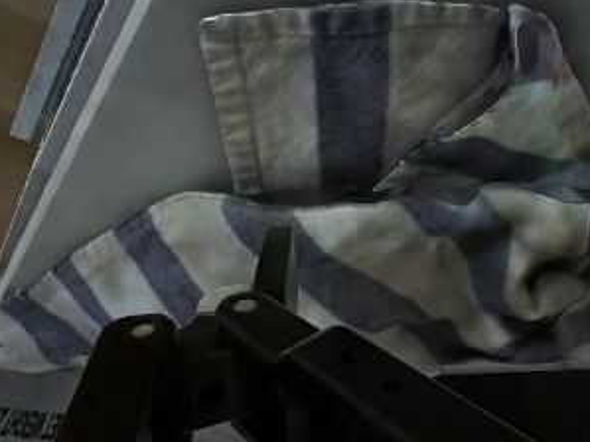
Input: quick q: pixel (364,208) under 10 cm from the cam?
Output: No
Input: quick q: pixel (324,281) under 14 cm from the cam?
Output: No
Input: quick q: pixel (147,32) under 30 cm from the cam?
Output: Yes
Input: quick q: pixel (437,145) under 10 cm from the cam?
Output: No
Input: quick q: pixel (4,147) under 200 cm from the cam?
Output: Yes
